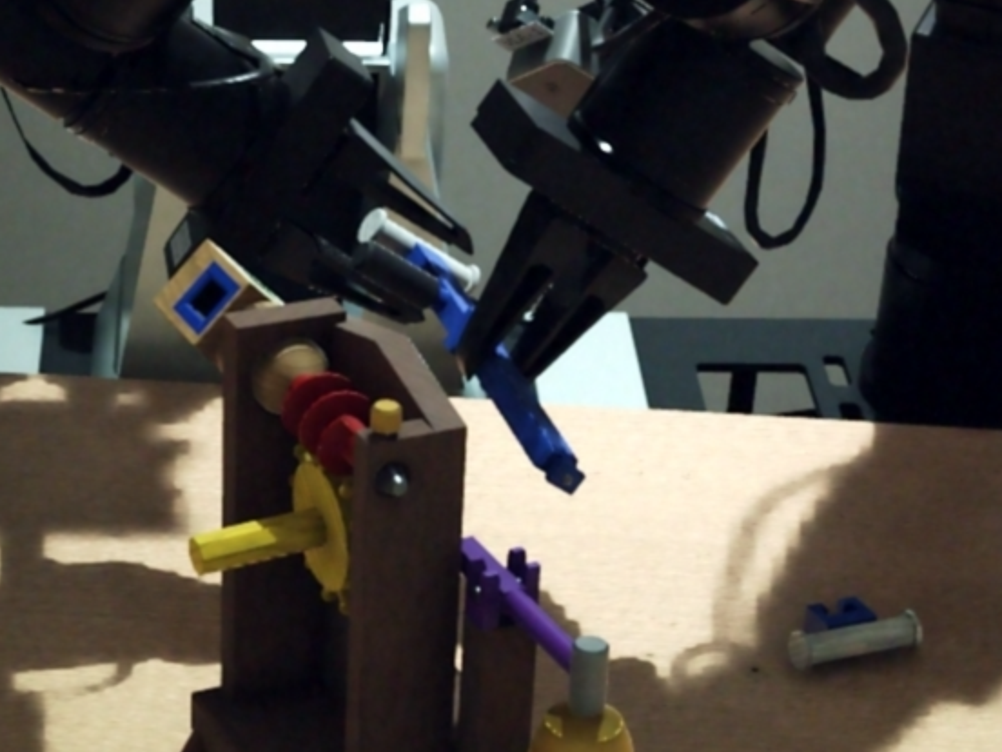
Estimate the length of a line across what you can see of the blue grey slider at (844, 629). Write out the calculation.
Physical size ~ 5.2 cm
Endpoints: (788, 641), (916, 616)
Size in pixels = sqrt((916 - 788)**2 + (641 - 616)**2) = 130 px
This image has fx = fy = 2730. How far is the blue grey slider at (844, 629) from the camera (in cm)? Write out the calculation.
Distance = focal length * physical size / size in pixels = 2730 * 5.2 / 130 = 109.2 cm
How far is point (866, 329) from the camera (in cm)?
142.8
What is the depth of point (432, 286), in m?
1.016
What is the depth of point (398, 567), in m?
0.827
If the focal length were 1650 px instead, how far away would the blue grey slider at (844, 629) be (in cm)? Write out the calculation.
Distance = focal length * physical size / size in pixels = 1650 * 5.2 / 130 = 66.0 cm
